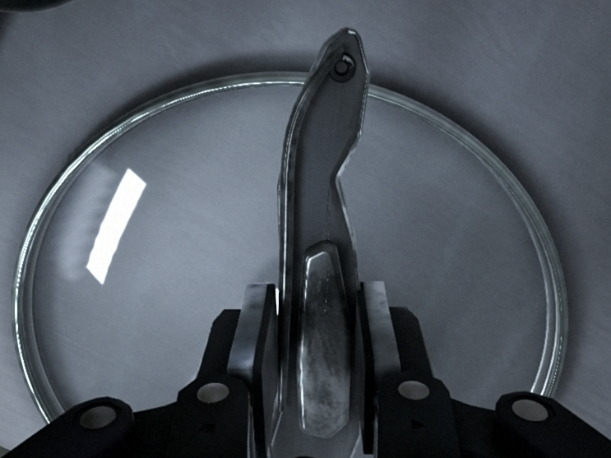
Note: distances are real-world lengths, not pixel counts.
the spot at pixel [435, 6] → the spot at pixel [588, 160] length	8.8 cm.
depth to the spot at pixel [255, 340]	12.2 cm.
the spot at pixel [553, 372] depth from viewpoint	27.8 cm.
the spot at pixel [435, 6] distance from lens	23.5 cm.
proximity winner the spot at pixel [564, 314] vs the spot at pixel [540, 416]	The spot at pixel [540, 416].
